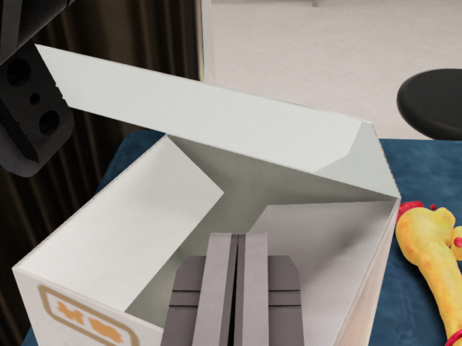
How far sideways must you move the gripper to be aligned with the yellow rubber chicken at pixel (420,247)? For the yellow rubber chicken at pixel (420,247): 12 cm to the right.
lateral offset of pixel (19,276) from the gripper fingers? Probably 7 cm to the left.
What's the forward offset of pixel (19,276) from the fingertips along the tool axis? Close to 3 cm.
